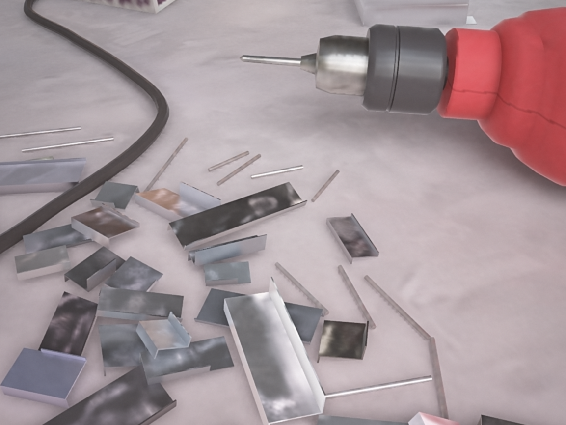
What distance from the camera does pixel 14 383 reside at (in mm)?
202

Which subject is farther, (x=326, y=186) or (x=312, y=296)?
(x=326, y=186)

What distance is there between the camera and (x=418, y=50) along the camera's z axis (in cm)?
28.3

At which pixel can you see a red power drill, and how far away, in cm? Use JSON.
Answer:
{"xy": [514, 61], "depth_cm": 27.2}

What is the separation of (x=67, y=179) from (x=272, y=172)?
95mm

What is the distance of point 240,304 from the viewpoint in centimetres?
22.5

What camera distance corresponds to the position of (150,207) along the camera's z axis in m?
0.284

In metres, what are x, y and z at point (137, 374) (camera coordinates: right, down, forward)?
(-0.046, 0.051, 0.206)

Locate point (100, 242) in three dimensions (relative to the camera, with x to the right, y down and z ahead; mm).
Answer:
(-73, 12, 258)

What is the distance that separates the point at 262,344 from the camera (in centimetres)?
21.0

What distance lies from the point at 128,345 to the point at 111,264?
0.039 metres

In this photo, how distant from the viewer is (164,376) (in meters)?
0.201

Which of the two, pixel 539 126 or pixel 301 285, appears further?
pixel 539 126

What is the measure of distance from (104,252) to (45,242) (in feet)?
0.089

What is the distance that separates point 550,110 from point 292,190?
4.38 inches

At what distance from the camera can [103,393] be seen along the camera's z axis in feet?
0.655

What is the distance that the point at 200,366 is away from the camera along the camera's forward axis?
205 mm

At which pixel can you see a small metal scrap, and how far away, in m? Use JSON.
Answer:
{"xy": [138, 301], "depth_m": 0.228}

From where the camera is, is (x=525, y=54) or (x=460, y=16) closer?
(x=525, y=54)
